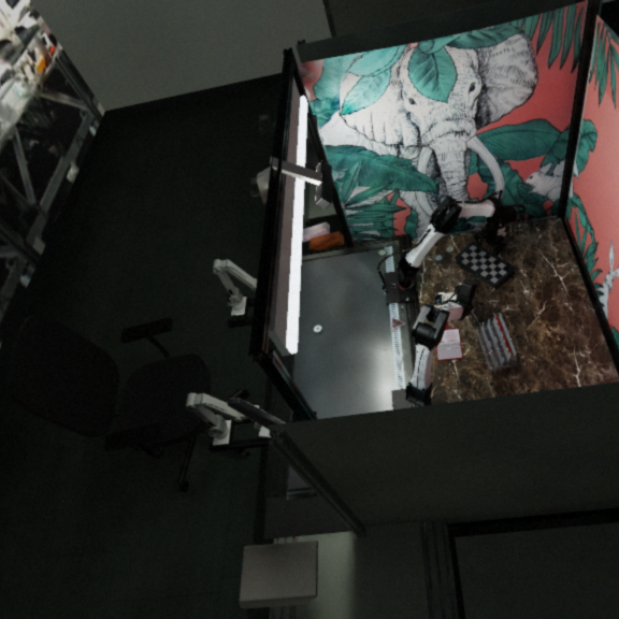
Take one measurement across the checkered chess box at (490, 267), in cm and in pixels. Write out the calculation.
Actual size ≈ 24.6 cm
Opposite edges: (463, 250), (508, 279)
Apparent size = sqrt((508 - 463)^2 + (279 - 250)^2) = 54 px
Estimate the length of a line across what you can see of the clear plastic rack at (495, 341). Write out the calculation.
Actual size ≈ 21.4 cm
Opposite edges: (488, 319), (505, 368)
Apparent size = sqrt((505 - 488)^2 + (368 - 319)^2) = 52 px
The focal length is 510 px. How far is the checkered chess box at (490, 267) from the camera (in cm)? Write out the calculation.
Distance = focal length * actual size / apparent size = 510 * 24.6 / 54 = 232.3 cm
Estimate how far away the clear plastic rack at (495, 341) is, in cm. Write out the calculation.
Distance = focal length * actual size / apparent size = 510 * 21.4 / 52 = 209.9 cm
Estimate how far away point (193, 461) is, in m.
2.880
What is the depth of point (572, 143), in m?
2.094
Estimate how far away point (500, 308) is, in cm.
217.2
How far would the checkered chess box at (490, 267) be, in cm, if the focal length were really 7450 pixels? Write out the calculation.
Distance = focal length * actual size / apparent size = 7450 * 24.6 / 54 = 3393.9 cm
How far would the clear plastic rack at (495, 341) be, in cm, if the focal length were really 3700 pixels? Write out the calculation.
Distance = focal length * actual size / apparent size = 3700 * 21.4 / 52 = 1522.7 cm
